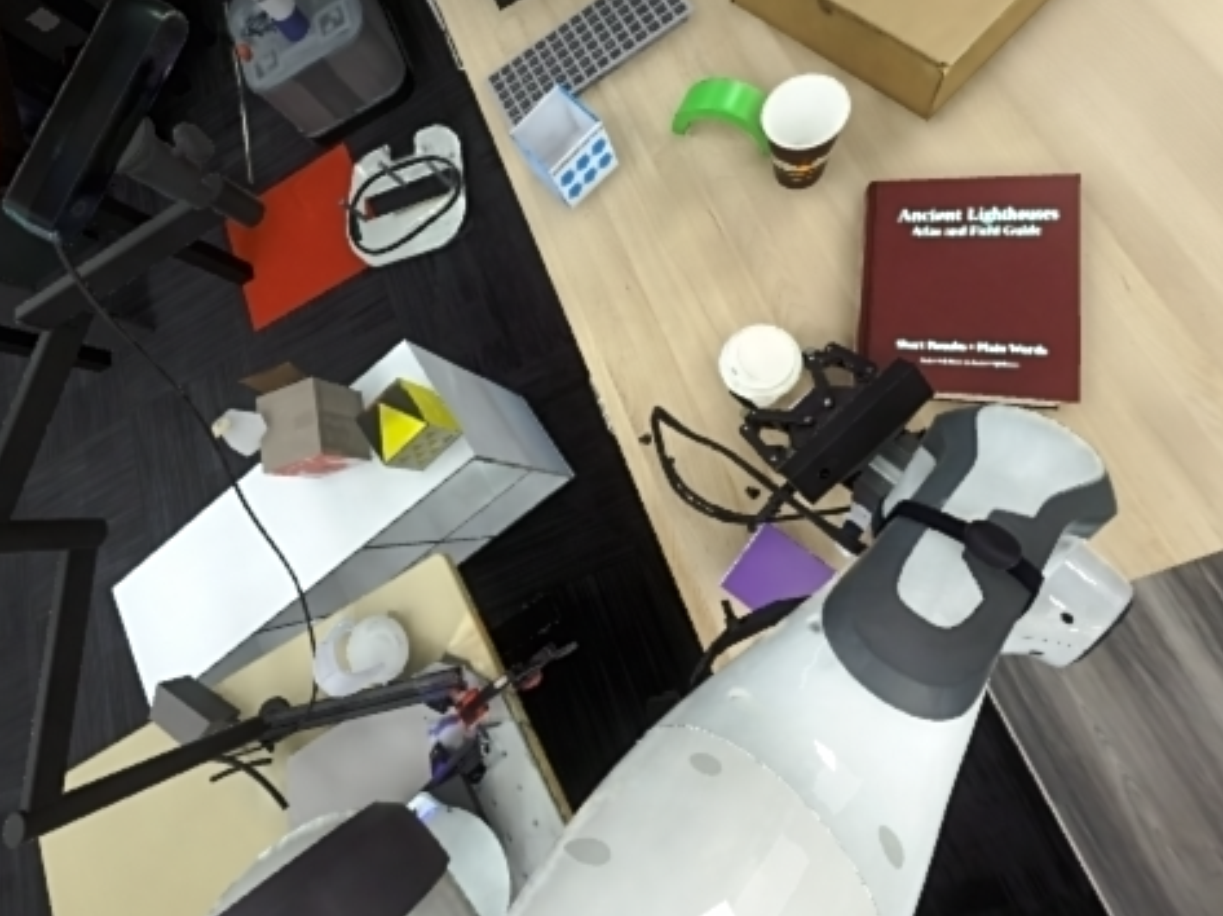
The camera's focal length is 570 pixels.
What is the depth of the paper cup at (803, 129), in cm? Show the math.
Actual size ~ 9.1 cm
Edge pixels: (763, 112), (834, 143)
Size in the image = sqrt((834 - 763)**2 + (143 - 112)**2) = 77 px
Depth = focal length * actual size / size in the image = 570 * 9.1 / 77 = 67.4 cm
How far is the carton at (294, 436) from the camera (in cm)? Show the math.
Actual size ~ 19.8 cm
Edge pixels: (279, 475), (318, 378)
Size in the image = sqrt((318 - 279)**2 + (475 - 378)**2) = 105 px
Depth = focal length * actual size / size in the image = 570 * 19.8 / 105 = 107.5 cm
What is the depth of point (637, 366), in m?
0.735
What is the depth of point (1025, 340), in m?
0.575
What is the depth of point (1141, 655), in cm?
119.8
